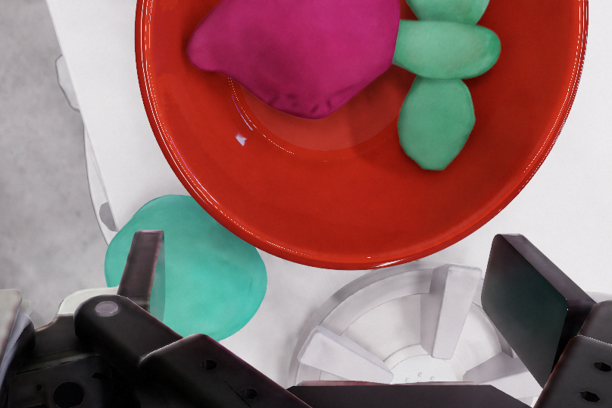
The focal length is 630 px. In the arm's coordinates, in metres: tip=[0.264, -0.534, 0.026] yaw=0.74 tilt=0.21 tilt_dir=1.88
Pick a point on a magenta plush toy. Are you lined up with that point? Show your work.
Magenta plush toy: at (356, 42)
Going straight down, the gripper lands at: (268, 196)
Gap right in the picture ≈ 0.025 m
Gap up in the picture ≈ 0.058 m
Picture right, in the arm's axes = (cos(yaw), sin(yaw)) = (cos(0.74), sin(0.74)) = (0.738, 0.674)
Picture up, in the arm's axes = (-sin(yaw), cos(yaw)) = (-0.674, 0.738)
Move = gap right · picture right + gap up · picture up = 0.025 · (0.738, 0.674) + 0.058 · (-0.674, 0.738) = (-0.021, 0.060) m
Target = tip + move = (0.264, -0.534) + (-0.021, 0.060) = (0.243, -0.474) m
Distance to move = √((-0.021)² + 0.060²) = 0.064 m
Lined up (within 0.02 m)? 0.064 ≥ 0.02, so no
